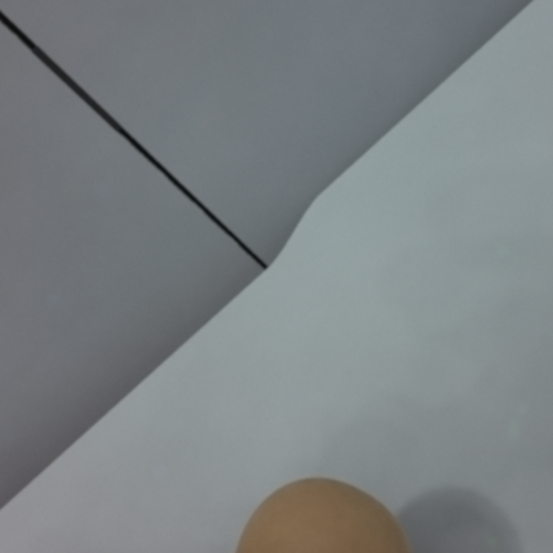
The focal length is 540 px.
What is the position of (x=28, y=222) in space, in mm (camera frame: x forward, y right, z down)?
(325, -145, -31)

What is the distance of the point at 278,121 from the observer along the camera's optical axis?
0.35 m

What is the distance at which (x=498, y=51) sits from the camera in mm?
358

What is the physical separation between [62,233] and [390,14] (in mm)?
247

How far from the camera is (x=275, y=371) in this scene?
31.6 cm

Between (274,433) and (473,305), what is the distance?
0.411 ft

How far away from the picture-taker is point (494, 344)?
0.24m

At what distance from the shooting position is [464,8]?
0.36 metres

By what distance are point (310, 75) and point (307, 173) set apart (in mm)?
65

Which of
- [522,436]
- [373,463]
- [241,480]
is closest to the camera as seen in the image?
[522,436]

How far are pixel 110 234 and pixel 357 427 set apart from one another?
19.6 cm

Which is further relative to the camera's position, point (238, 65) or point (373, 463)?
point (238, 65)

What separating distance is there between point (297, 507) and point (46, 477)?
30.4cm

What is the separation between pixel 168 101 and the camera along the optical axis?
0.32 metres

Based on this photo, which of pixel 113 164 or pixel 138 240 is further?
pixel 138 240

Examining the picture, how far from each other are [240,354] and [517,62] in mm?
257

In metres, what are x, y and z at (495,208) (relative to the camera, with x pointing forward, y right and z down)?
(0.288, 0.120, -0.037)

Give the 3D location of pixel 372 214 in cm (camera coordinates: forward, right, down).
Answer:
(34.2, 6.2, -3.9)

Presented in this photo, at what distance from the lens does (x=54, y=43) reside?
0.28m

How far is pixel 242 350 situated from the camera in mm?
342

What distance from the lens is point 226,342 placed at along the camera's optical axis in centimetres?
35.5

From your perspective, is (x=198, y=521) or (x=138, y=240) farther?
(x=138, y=240)

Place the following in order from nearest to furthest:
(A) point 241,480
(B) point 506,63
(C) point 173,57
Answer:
(A) point 241,480
(C) point 173,57
(B) point 506,63
